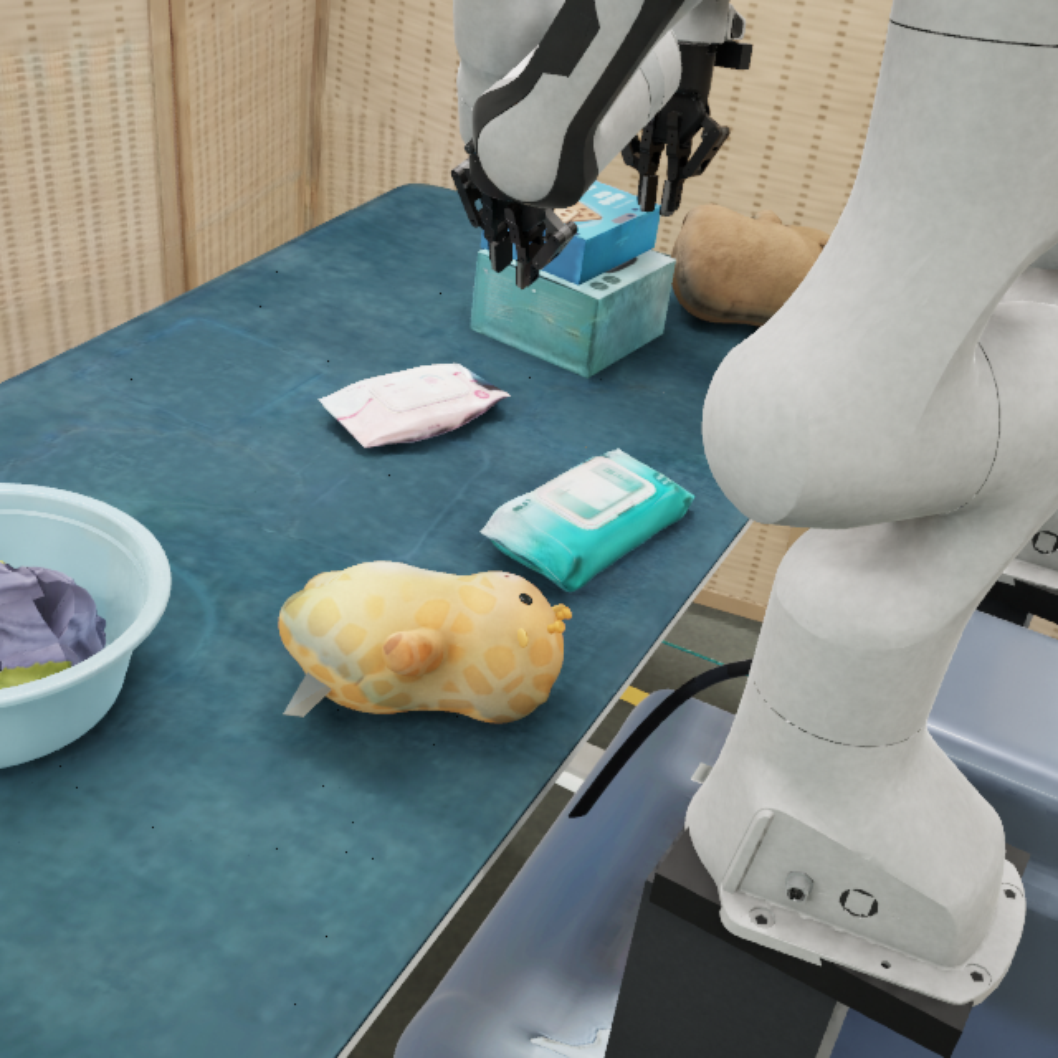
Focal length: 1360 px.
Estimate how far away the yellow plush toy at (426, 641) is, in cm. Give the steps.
Physical size ≈ 20.2 cm
Edges: (281, 637), (563, 645)
Size in pixels = sqrt((563 - 281)^2 + (645 - 637)^2) = 282 px
Depth = focal length * physical size / size in pixels = 1360 * 20.2 / 282 = 97.4 cm
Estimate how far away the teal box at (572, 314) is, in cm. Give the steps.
Physical size ≈ 22.6 cm
Edges: (471, 314), (666, 314)
Size in pixels = 666 - 471 = 195 px
Depth = focal length * physical size / size in pixels = 1360 * 22.6 / 195 = 157.6 cm
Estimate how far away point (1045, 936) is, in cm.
101.0
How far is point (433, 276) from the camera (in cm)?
165.8
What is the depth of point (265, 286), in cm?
158.1
